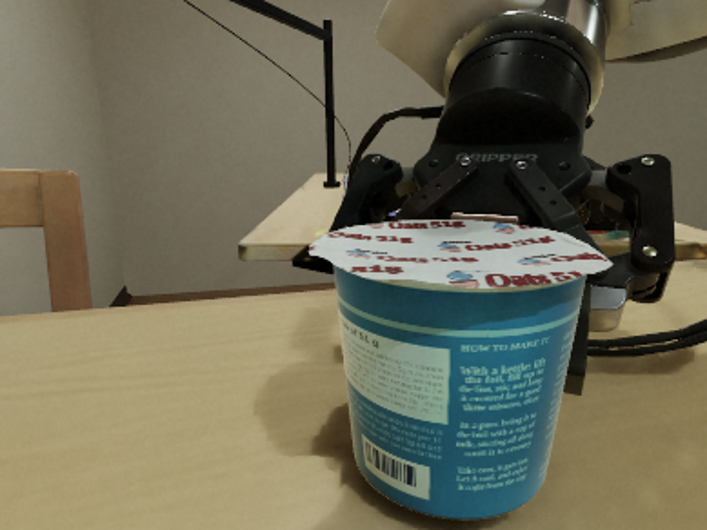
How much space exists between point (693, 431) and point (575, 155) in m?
0.13

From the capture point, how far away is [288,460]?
0.20 meters

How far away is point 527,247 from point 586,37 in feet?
0.47

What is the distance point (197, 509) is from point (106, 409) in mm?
92

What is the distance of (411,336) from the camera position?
0.14 metres

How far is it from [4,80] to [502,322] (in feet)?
6.01

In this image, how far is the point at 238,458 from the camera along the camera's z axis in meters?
0.20

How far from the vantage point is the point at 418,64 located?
0.918ft

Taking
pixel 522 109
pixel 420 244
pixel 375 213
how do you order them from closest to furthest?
pixel 420 244
pixel 522 109
pixel 375 213

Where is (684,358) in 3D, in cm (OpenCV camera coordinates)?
(19.2, 5.4, 27.4)

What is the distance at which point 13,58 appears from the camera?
1.53 m

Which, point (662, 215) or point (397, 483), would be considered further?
point (662, 215)

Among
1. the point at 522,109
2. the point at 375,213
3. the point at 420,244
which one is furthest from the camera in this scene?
the point at 375,213

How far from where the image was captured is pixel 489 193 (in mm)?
215

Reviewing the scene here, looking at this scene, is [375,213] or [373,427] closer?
[373,427]

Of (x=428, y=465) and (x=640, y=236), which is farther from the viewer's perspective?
(x=640, y=236)

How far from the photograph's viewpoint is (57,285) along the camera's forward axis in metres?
0.51

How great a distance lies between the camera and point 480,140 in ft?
0.78

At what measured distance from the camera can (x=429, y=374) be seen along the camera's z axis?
13.7 cm

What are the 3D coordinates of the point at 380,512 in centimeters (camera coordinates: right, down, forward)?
(1.0, 8.6, 16.8)

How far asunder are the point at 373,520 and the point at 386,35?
245 millimetres

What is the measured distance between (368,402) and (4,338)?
0.29 metres

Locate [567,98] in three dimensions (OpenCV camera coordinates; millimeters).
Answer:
(101, -78, 219)
